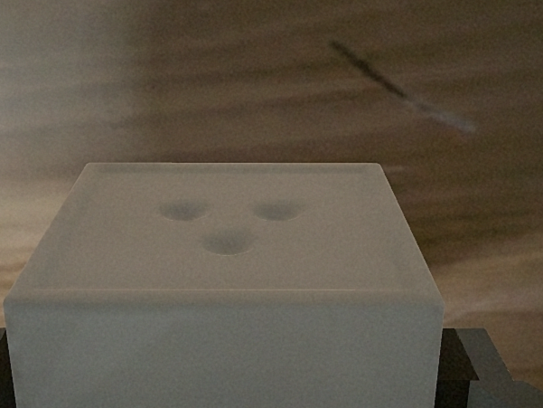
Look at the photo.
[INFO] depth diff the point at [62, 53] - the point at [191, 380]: 7.6 cm
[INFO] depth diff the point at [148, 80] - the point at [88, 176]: 4.4 cm
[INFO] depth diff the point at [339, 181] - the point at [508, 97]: -4.8 cm
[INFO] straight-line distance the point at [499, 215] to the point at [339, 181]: 7.3 cm
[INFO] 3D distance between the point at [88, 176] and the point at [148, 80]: 5.0 cm
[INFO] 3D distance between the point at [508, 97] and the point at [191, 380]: 11.4 cm
